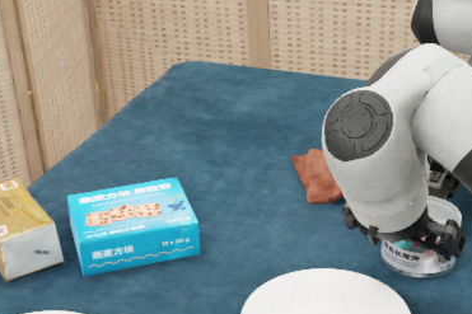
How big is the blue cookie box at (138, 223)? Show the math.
Actual span ≈ 16.2 cm
Edges: (74, 236), (193, 213)
Span in the image = √((193 - 74)² + (236 - 213)²) = 121 px
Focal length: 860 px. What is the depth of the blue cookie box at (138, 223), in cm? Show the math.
Distance = focal length × actual span / span in the image = 860 × 16.2 / 121 = 115.1 cm
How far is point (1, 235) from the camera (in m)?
1.100
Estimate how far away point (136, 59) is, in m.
2.284
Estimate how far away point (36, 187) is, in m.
1.346
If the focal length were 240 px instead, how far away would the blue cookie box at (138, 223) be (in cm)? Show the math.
Distance = focal length × actual span / span in the image = 240 × 16.2 / 121 = 32.1 cm
